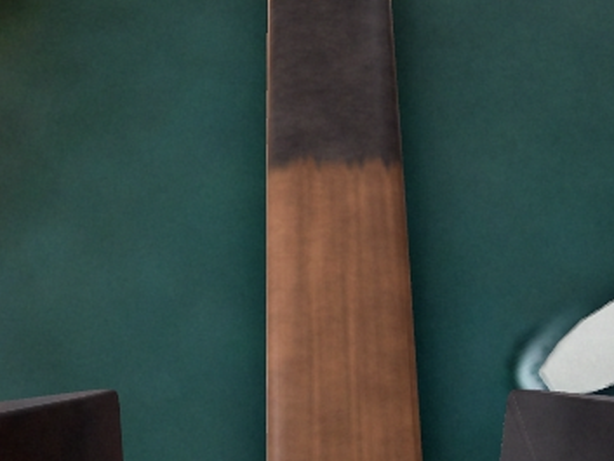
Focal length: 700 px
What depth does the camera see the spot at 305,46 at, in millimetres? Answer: 149
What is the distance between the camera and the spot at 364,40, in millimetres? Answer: 151
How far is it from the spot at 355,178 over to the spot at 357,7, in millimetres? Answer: 40
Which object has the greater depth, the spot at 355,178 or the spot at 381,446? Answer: spot at 355,178
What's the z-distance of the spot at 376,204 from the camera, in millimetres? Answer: 135
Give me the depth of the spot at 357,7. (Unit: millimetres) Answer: 154
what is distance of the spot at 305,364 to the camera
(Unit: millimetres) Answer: 121
